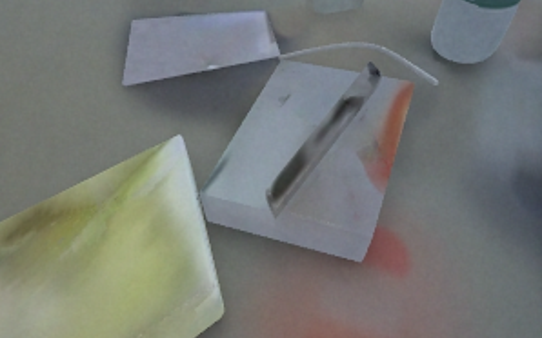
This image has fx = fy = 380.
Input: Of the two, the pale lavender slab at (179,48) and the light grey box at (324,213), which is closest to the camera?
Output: That would be the light grey box.
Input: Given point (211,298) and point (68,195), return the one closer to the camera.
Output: Point (211,298) is in front.
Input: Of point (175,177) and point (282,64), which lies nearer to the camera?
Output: Point (175,177) sits closer.
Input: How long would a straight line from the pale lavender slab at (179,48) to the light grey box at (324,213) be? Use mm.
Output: roughly 256 millimetres
